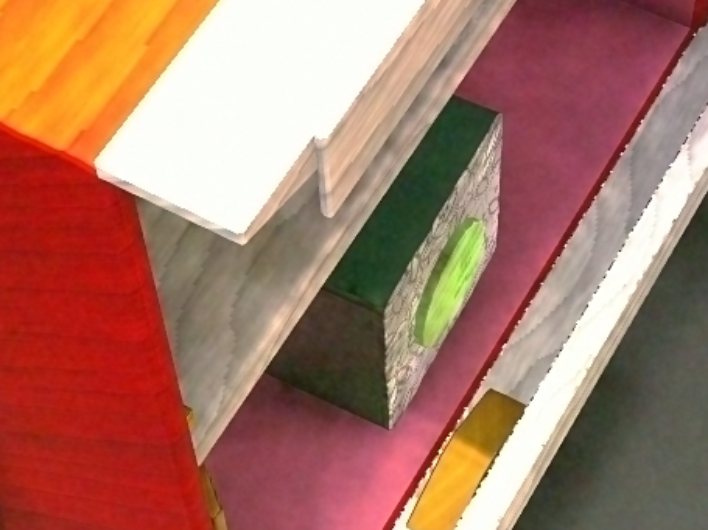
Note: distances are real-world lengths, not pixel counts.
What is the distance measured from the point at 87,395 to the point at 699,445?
0.20 meters

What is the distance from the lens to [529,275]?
297 mm

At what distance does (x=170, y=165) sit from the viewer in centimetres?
14.3

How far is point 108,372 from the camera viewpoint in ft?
0.57

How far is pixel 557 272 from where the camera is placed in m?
0.30

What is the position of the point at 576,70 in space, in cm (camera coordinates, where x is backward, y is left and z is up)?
(-31.8, -3.6, 3.2)

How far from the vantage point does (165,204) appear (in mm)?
142

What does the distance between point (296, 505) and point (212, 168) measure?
14.2cm

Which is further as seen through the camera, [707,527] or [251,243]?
[707,527]

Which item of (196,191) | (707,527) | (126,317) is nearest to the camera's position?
(196,191)

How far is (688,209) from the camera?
0.30m

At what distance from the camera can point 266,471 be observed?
0.28 metres

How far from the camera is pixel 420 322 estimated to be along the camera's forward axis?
26.9 cm

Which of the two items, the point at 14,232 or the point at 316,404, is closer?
the point at 14,232

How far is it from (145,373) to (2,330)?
1.8 cm

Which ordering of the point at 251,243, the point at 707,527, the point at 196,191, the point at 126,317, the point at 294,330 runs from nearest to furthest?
the point at 196,191, the point at 126,317, the point at 251,243, the point at 294,330, the point at 707,527

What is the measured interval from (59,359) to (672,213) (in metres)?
0.14

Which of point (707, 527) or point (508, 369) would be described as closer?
point (508, 369)

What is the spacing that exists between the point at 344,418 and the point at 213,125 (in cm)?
14.5

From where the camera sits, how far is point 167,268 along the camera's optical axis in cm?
22.2

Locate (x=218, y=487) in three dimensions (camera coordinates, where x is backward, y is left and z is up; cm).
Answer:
(-28.1, 1.9, -3.2)

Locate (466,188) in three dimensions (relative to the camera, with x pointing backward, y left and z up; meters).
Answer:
(-0.266, -0.015, 0.010)

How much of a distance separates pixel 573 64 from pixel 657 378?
0.252ft
